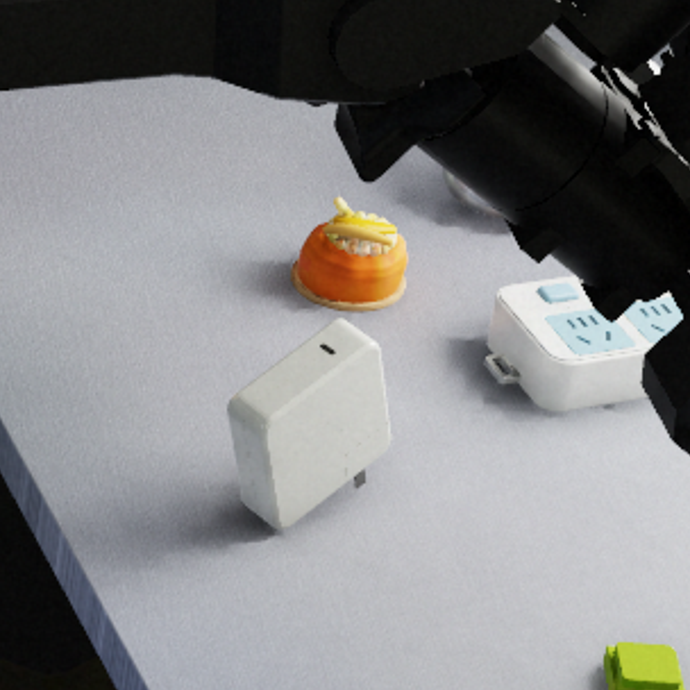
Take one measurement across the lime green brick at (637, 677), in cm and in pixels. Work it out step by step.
Real size ≈ 3.3 cm
Endpoints: (606, 677), (683, 677)
Apparent size = 683 − 606 = 77 px
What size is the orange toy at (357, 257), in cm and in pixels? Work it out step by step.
Real size ≈ 5.1 cm
Endpoints: (333, 309), (377, 217)
Apparent size = √((377 − 333)² + (309 − 217)²) = 102 px
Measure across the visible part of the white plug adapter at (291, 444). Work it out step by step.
Real size ≈ 8.0 cm
Endpoints: (240, 483), (383, 376)
Apparent size = √((383 − 240)² + (483 − 376)²) = 179 px
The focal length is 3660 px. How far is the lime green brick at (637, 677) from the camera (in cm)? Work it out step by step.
Depth = focal length × real size / apparent size = 3660 × 3.3 / 77 = 156.9 cm
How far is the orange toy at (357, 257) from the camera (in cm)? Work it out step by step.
Depth = focal length × real size / apparent size = 3660 × 5.1 / 102 = 183.0 cm
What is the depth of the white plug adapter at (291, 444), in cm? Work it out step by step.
Depth = focal length × real size / apparent size = 3660 × 8.0 / 179 = 163.6 cm
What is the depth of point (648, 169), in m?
1.244
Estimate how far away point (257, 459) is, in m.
1.630
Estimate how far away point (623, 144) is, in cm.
123.6
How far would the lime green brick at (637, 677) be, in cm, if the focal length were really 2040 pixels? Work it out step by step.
Depth = focal length × real size / apparent size = 2040 × 3.3 / 77 = 87.4 cm
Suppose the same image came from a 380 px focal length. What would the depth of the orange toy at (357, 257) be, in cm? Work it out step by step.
Depth = focal length × real size / apparent size = 380 × 5.1 / 102 = 19.0 cm
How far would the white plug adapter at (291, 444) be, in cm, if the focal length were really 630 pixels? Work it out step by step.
Depth = focal length × real size / apparent size = 630 × 8.0 / 179 = 28.2 cm
